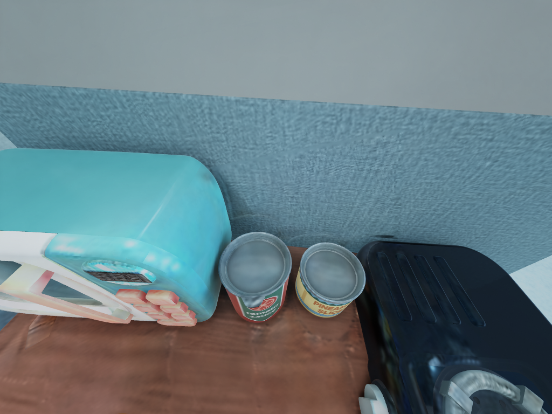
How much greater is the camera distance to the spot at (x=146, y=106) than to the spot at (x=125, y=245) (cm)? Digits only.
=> 5.6
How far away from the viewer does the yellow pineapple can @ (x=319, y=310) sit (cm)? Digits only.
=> 19.6
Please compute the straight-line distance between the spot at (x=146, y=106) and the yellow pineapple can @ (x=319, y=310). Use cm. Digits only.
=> 25.6
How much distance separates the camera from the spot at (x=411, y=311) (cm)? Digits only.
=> 18.1
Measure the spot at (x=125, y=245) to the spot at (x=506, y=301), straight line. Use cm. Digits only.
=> 34.5
